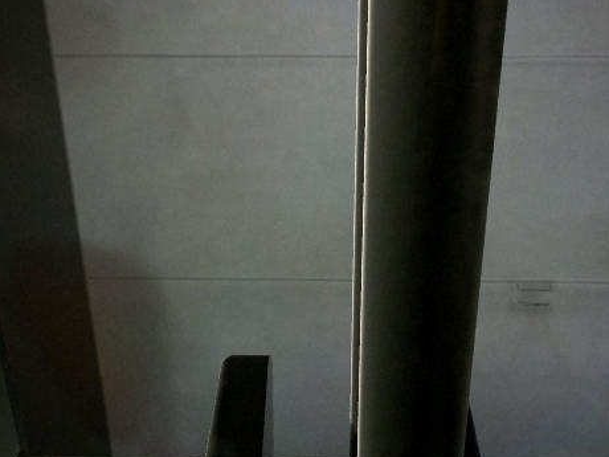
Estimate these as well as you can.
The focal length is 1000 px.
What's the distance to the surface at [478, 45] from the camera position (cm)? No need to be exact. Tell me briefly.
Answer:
Depth: 6 centimeters.
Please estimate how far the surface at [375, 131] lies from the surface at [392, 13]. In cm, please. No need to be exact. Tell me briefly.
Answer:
My estimate is 1 centimeter.
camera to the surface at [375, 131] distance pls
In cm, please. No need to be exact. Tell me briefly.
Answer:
It's roughly 7 centimeters from the lens.
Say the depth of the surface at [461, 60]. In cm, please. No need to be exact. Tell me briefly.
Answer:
Close to 6 centimeters.
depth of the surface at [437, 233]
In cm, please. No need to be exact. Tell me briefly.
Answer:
Somewhere near 7 centimeters.
